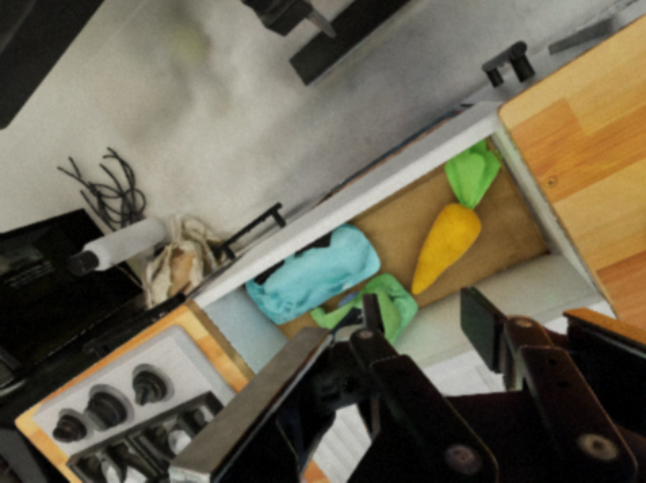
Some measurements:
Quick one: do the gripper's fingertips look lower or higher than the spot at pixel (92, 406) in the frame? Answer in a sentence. The gripper's fingertips are higher in the frame.
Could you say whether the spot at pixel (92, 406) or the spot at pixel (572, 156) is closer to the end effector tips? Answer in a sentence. The spot at pixel (572, 156) sits closer.
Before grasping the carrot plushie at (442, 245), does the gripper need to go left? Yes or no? no
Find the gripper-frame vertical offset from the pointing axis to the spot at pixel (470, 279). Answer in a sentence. Move the gripper 60 millimeters down.
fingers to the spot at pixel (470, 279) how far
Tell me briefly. Close to 237 millimeters.
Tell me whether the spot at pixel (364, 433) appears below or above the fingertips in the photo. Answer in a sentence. In the photo, the spot at pixel (364, 433) is below the fingertips.
